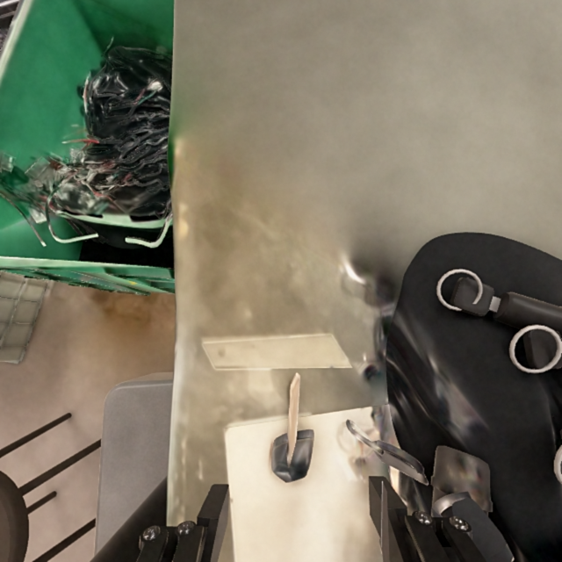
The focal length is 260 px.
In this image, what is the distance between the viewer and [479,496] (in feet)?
0.39

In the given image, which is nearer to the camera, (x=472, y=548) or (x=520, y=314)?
(x=472, y=548)

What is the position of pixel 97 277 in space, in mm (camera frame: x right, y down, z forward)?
(-368, -6, 530)

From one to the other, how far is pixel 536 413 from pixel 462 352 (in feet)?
0.12

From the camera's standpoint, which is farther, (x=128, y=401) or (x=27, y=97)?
(x=128, y=401)

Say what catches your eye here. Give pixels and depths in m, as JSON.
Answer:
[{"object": "stool", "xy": [15, 521], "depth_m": 0.551}]

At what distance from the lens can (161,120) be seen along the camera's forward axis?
629mm

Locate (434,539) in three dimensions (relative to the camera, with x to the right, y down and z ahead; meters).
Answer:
(0.045, 0.076, 0.078)

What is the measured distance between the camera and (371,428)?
0.17 m

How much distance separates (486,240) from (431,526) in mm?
172

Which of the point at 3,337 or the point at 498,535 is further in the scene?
the point at 3,337

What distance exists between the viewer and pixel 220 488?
0.363 ft

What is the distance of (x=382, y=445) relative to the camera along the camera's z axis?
0.14 metres

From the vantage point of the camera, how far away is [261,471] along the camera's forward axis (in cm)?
16.3

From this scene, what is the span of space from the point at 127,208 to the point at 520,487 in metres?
0.64

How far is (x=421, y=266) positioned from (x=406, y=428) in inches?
4.02

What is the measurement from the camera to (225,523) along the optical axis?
0.349ft

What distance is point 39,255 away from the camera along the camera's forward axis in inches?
22.19
